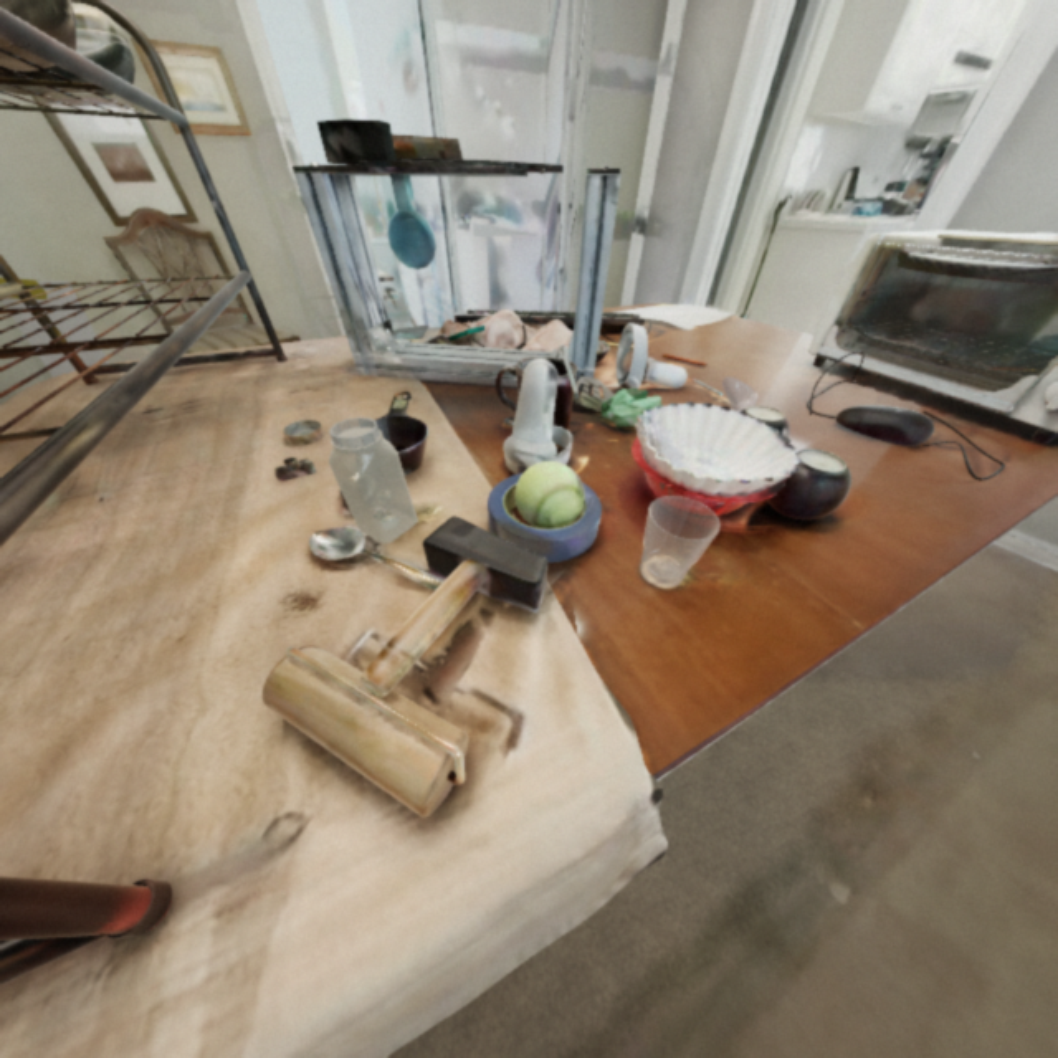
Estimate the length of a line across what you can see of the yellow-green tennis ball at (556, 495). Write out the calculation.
Real size ~ 6.3 cm
Edge pixels: (514, 495), (584, 495)
Apparent size = 584 - 514 = 70 px
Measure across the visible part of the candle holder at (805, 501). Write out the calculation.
Real size ~ 4.8 cm
Edge pixels: (808, 518), (810, 470)
Apparent size = sqrt((810 - 808)**2 + (518 - 470)**2) = 48 px
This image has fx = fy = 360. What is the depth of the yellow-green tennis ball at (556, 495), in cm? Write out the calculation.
Depth = focal length * real size / apparent size = 360 * 6.3 / 70 = 32.4 cm
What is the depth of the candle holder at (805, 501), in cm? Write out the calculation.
Depth = focal length * real size / apparent size = 360 * 4.8 / 48 = 36.0 cm
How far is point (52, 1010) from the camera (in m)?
0.141
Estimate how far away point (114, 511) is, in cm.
36.1
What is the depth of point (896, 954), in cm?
65.4
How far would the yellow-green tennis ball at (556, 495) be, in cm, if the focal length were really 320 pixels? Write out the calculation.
Depth = focal length * real size / apparent size = 320 * 6.3 / 70 = 28.8 cm
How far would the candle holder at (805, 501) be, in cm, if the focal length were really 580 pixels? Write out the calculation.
Depth = focal length * real size / apparent size = 580 * 4.8 / 48 = 58.0 cm
